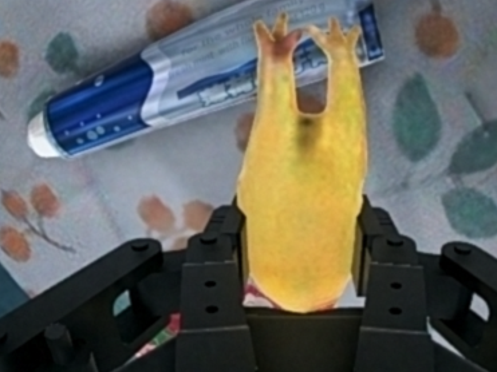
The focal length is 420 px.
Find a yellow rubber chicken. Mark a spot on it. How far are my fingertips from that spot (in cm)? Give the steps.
Where the fingertips would meet: pixel (300, 224), depth ≈ 15.2 cm
Yellow rubber chicken: pixel (302, 175), depth ≈ 12.2 cm
Ahead = object depth − fingertip depth = 12.2 − 15.2 = -3.0 cm
Right of the fingertips ≈ 0.0 cm
Down from the fingertips ≈ -1.9 cm
Distance = √(ahead² + right² + down²) = √((-3.0)² + 0.0² + (-1.9)²) = 3.6 cm
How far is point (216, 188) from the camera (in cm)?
22.7
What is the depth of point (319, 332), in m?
0.077
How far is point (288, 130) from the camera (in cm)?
12.7
